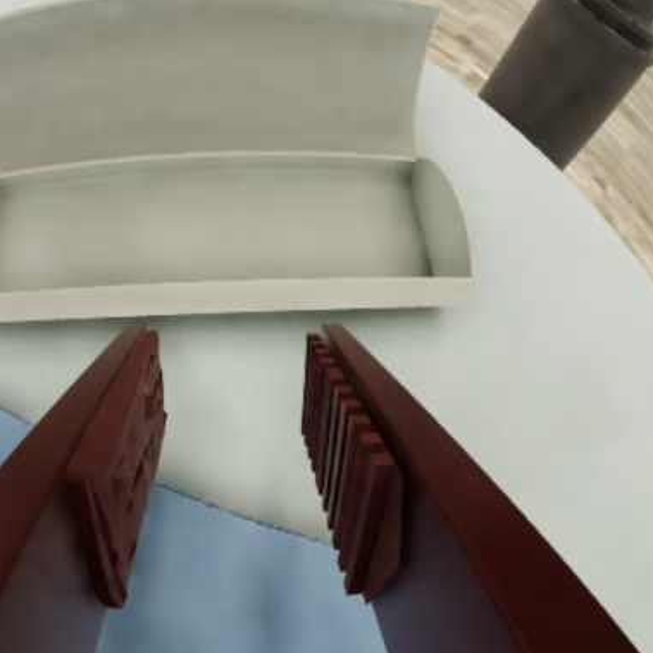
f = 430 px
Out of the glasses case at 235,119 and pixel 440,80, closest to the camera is the glasses case at 235,119.
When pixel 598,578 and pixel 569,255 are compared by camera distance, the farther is pixel 569,255.
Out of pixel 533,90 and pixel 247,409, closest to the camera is pixel 247,409.
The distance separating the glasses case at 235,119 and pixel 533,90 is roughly 47 cm.
